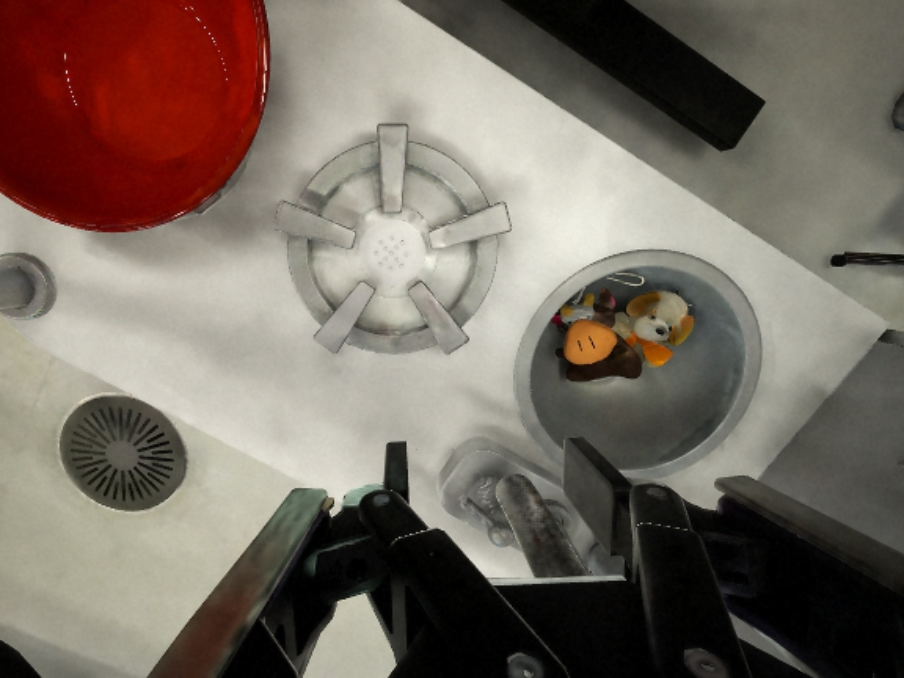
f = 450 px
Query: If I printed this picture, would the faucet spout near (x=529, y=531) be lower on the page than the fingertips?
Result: Yes.
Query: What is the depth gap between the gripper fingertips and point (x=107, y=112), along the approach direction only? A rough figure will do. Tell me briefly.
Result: About 11 cm along the axis.
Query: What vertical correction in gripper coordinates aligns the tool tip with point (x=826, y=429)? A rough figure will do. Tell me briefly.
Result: The gripper should go 4 cm down.
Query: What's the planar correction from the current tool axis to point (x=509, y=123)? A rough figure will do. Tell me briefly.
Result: You'd move 4 cm right and 15 cm up.
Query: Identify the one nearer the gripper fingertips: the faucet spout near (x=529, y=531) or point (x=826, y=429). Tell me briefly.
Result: closer: the faucet spout near (x=529, y=531)
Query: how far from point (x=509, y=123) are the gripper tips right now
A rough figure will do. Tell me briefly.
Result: Looks like 21 cm.
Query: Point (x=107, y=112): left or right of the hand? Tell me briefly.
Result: Confirmed: left.
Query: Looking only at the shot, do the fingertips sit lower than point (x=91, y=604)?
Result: No.
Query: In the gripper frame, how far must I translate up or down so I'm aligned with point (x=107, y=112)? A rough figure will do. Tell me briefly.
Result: Moving 15 cm up aligns it.
